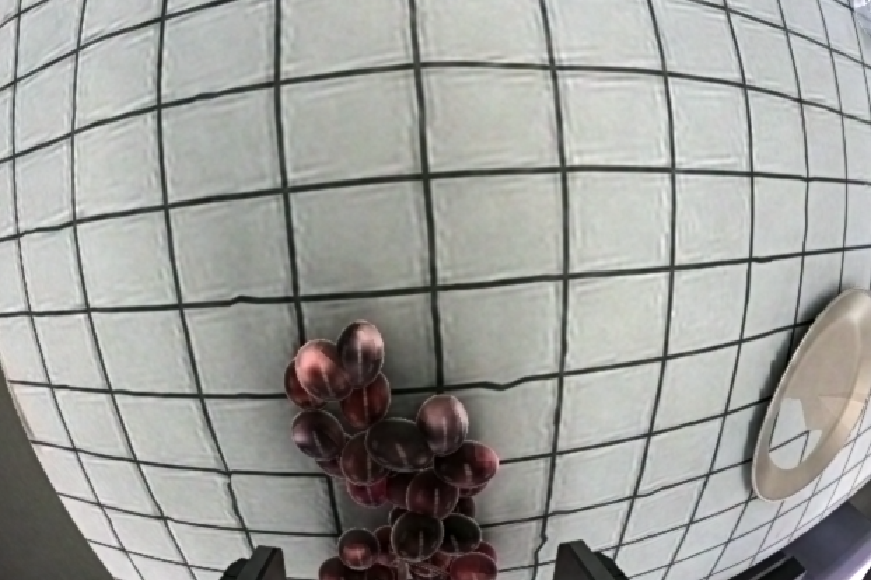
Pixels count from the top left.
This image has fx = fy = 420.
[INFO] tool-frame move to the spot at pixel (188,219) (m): left 0.084; up 0.115; forward 0.017
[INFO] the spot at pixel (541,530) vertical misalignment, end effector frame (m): down 0.024
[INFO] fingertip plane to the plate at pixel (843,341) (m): 0.032
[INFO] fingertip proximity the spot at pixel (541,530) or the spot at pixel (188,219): spot at pixel (541,530)
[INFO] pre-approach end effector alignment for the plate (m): right 0.259; up 0.056
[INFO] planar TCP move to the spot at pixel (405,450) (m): left 0.005; up 0.040
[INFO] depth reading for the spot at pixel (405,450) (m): 0.118
